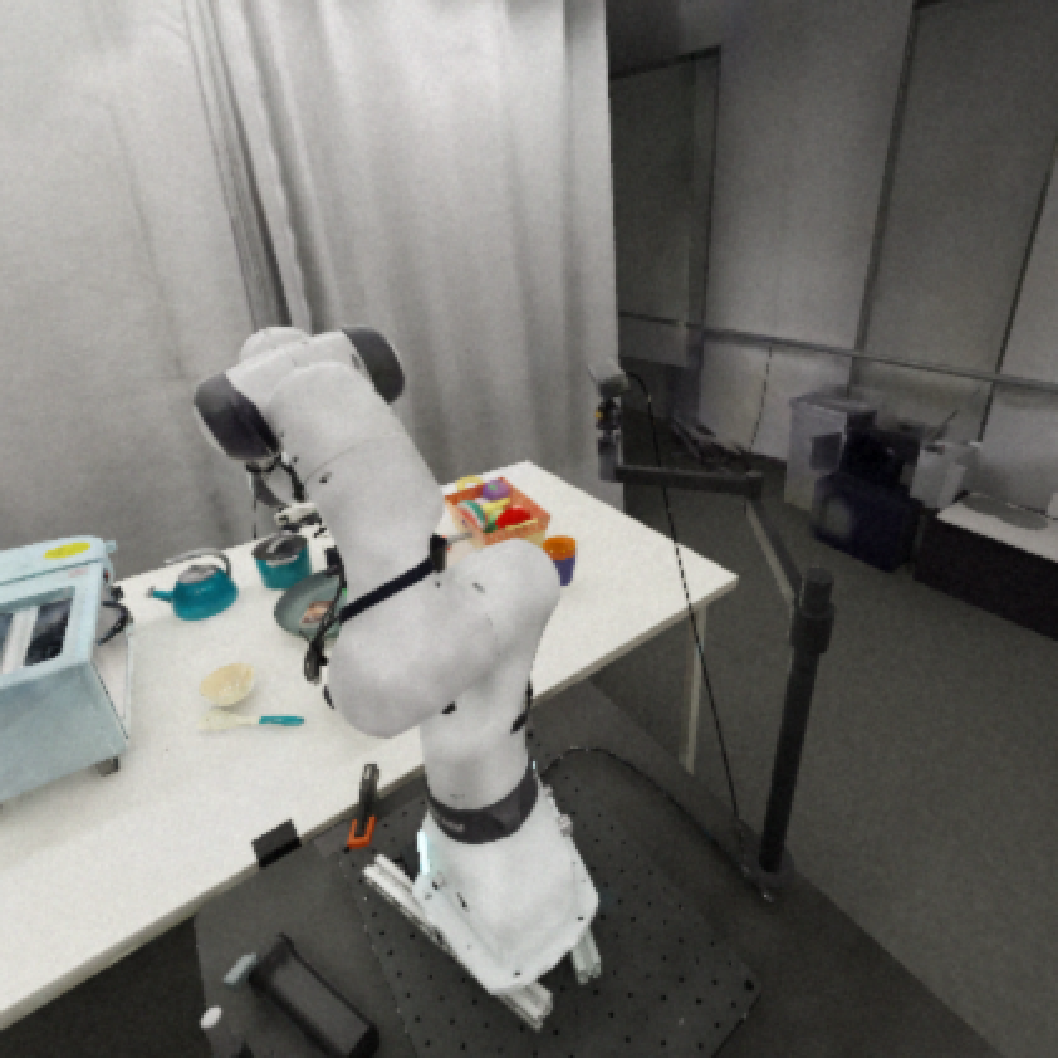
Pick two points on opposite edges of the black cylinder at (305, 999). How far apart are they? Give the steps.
Real span ≈ 16.8 cm
Endpoints: (247, 955), (374, 1052)
Apparent span = sqrt((374 - 247)^2 + (1052 - 955)^2) = 160 px
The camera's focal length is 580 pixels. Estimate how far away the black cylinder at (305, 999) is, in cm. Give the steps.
Distance from the camera = focal length * real span / apparent span = 580 * 16.8 / 160 = 60.9 cm
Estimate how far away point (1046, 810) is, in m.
1.66
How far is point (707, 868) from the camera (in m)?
0.74
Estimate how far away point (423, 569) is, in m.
0.52
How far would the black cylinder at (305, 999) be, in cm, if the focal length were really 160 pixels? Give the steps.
Distance from the camera = focal length * real span / apparent span = 160 * 16.8 / 160 = 16.8 cm
